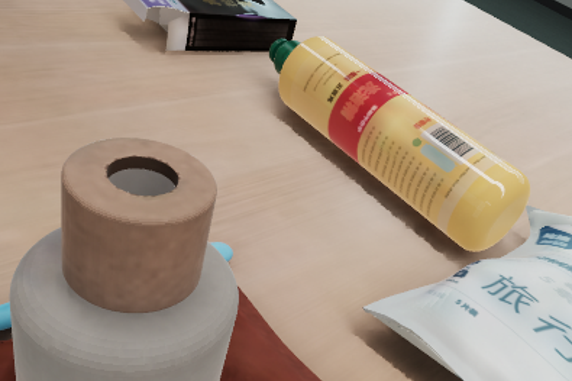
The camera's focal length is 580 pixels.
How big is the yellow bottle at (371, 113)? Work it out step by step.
Real span ≈ 20.0 cm
Opposite edges: (293, 50), (512, 226)
Span in the image = √((512 - 293)² + (226 - 50)²) = 281 px
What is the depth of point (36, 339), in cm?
14.5
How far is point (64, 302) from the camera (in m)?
0.15
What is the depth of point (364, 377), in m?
0.27
